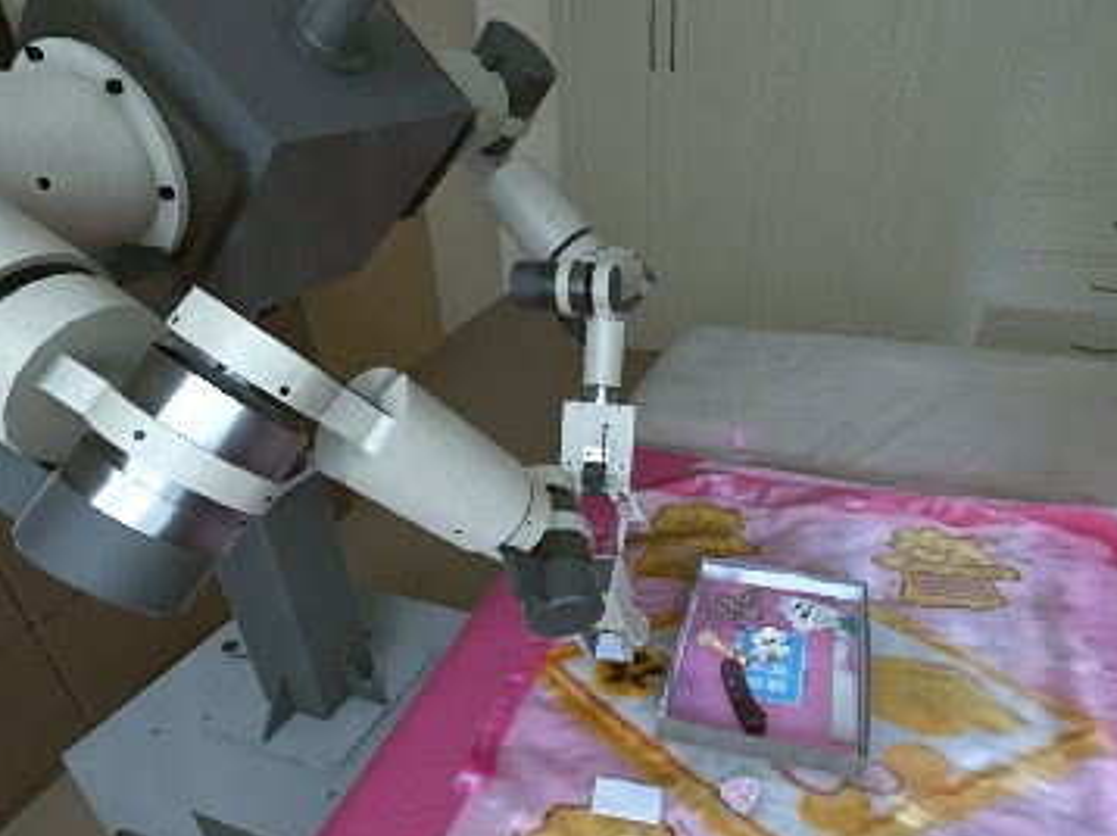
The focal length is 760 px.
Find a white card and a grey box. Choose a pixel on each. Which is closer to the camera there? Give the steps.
White card: at (634, 809), depth: about 78.2 cm
Grey box: at (706, 566), depth: about 111.0 cm
Comparison: 78.2 < 111.0
Closer to the camera: white card
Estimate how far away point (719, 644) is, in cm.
97.7
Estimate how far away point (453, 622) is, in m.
1.36
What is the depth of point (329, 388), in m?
0.36
